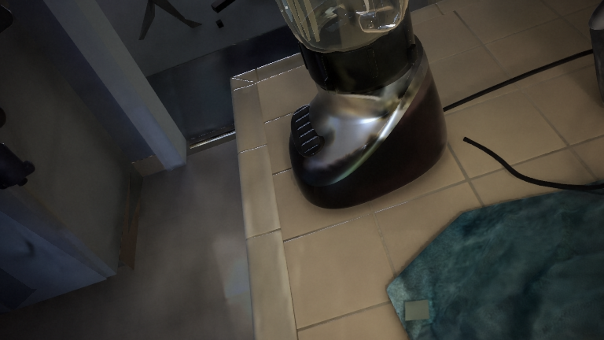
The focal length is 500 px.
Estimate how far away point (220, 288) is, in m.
1.692
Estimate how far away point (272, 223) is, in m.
0.588
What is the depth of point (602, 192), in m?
0.474
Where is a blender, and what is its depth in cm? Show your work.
Pixel: (333, 143)
Edge pixels: (291, 168), (438, 95)
Span in the image = √((438 − 291)² + (168 − 95)²) = 164 px
Actual span ≈ 18.0 cm
Depth = focal length × actual span ÷ span in the image = 500 × 18.0 ÷ 164 = 54.9 cm
